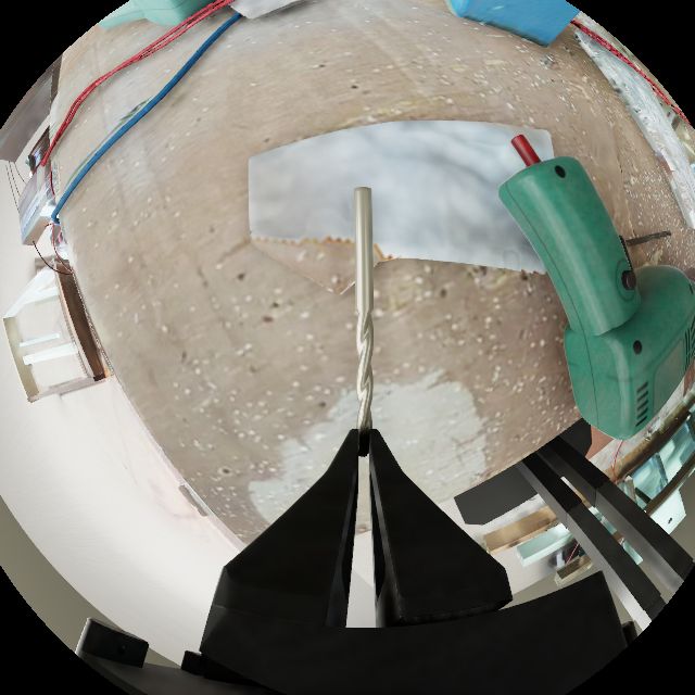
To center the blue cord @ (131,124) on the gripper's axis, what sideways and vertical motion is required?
Shift 14.9 cm left and 16.3 cm up.
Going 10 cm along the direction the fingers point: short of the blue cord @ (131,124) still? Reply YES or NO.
NO
